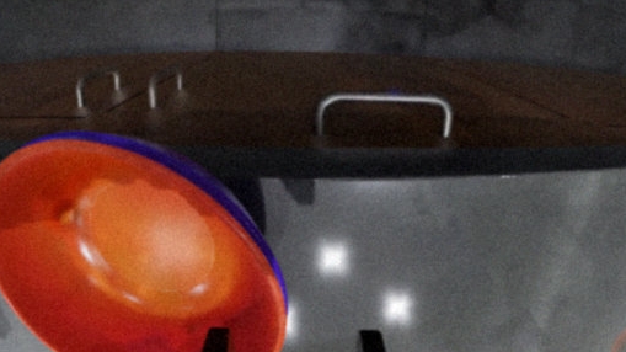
The gripper's remaining advance to be level with the red bowl seen at (143,244) is 6 cm.
The distance from the camera to the surface at (5,171) is 11 cm.
The forward offset of the surface at (271,331) from the gripper's fingertips along the approach axis is 3 cm.
The end effector reaches the surface at (85,147) with its fingertips after moving 7 cm to the left, 6 cm up and 1 cm forward.
In the camera picture, the jaws need to travel toward the surface at (5,171) by going up.
Relative to the jaws, the side-to-side position of the red bowl seen at (143,244) is 8 cm to the left.
